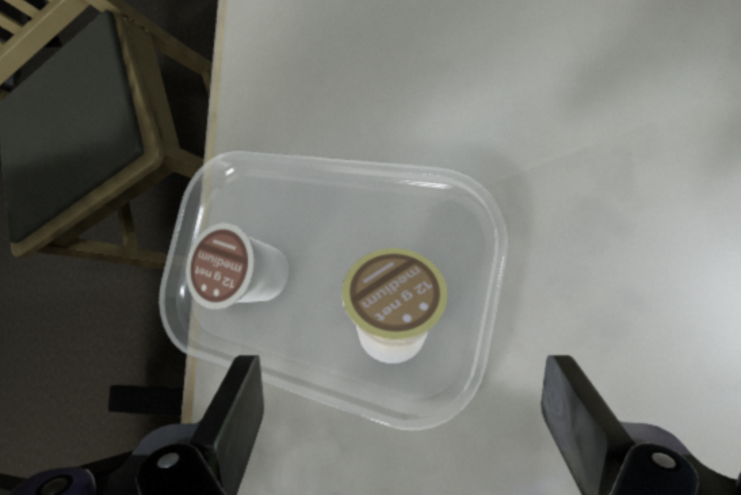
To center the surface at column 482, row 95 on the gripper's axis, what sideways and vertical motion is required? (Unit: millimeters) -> 54 millimeters to the right and 83 millimeters up, then it's aligned.
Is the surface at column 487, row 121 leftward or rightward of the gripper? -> That's right.
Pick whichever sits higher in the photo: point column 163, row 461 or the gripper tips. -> In the photo, the gripper tips appear higher than point column 163, row 461.
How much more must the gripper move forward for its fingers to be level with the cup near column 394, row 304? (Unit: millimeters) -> Around 59 millimeters forward.
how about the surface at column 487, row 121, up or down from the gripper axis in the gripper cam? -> Move up in the image.
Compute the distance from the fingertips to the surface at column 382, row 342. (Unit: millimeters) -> The gap is 63 millimeters.
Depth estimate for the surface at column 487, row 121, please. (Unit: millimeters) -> Maybe 258 millimeters.
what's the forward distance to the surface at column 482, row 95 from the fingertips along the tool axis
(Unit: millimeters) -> 149 millimeters ahead.
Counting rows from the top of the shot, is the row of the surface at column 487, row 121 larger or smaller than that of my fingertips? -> The row number is smaller for the surface at column 487, row 121.
